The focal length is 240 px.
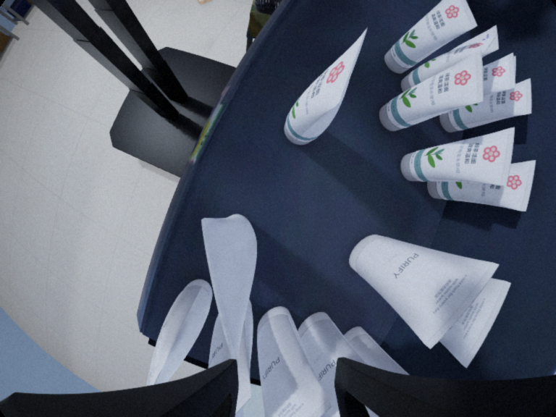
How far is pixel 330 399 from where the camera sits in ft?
0.500

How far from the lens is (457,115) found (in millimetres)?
236

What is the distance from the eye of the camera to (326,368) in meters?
0.181

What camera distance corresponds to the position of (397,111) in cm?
22.4

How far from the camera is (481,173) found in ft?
0.489

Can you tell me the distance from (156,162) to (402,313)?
1126 millimetres

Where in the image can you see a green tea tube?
(425, 166)

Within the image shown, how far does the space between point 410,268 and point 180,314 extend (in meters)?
0.190

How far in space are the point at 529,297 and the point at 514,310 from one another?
2.0 cm

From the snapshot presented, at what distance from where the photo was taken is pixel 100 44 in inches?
13.70

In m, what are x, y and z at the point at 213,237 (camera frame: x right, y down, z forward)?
(-0.029, 0.013, 0.102)

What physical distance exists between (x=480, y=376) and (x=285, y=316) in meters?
0.222

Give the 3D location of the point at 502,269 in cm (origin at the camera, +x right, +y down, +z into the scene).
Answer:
(23.2, 6.3, 16.0)

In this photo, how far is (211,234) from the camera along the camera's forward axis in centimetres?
10.1

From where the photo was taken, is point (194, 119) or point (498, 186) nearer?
point (498, 186)

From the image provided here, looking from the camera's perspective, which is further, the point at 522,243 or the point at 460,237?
the point at 460,237

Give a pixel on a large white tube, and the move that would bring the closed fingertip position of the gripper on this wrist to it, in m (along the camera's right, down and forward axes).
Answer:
(227,258), offset (-0.029, -0.037, 0.041)

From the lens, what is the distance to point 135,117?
977 millimetres

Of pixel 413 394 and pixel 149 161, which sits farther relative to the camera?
pixel 149 161
